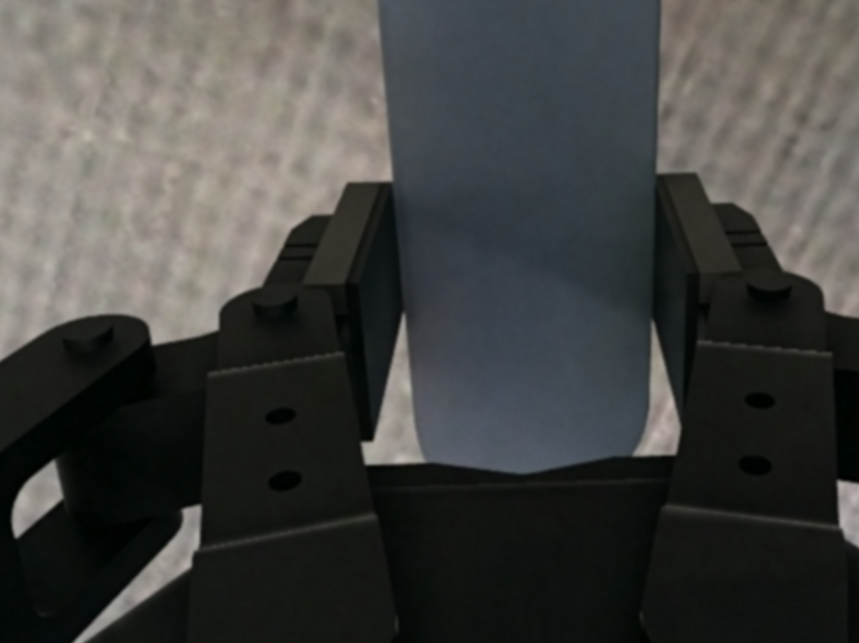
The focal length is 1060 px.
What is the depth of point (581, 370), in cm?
16.2
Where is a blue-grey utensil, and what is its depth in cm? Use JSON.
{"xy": [489, 197], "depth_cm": 15.0}
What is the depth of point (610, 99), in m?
0.146
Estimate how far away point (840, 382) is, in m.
0.112
